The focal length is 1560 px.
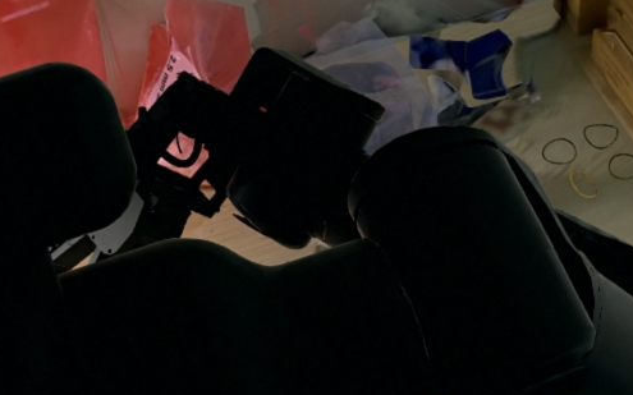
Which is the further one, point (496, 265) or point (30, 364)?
point (496, 265)

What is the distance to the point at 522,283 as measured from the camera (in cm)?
76.0

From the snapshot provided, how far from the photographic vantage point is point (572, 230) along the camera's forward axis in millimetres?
1091

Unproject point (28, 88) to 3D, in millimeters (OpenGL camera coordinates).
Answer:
(-123, 47, -679)

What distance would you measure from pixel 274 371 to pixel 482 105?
2.663ft

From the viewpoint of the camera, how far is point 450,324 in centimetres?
75.6

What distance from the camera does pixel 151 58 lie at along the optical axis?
1.455 metres

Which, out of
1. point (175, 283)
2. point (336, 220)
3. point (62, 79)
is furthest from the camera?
point (336, 220)

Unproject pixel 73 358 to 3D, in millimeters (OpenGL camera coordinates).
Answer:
(-109, -72, -717)

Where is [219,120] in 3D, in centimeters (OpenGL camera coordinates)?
(-7.4, 5.9, -120.5)

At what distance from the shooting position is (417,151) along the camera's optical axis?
0.791m

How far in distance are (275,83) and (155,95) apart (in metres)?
0.238

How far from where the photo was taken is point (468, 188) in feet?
2.566

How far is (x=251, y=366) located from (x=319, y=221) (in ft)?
1.496

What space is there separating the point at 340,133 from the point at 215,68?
26.8cm

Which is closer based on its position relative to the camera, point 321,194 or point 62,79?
point 62,79

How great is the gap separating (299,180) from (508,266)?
16.16 inches

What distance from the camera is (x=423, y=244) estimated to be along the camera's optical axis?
772 millimetres

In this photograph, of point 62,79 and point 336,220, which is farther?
point 336,220

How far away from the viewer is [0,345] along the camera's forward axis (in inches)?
27.44

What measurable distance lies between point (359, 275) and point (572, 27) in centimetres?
86.3

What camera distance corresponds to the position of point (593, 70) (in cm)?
152.0

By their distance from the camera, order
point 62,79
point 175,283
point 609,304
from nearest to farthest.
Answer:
point 62,79 → point 175,283 → point 609,304
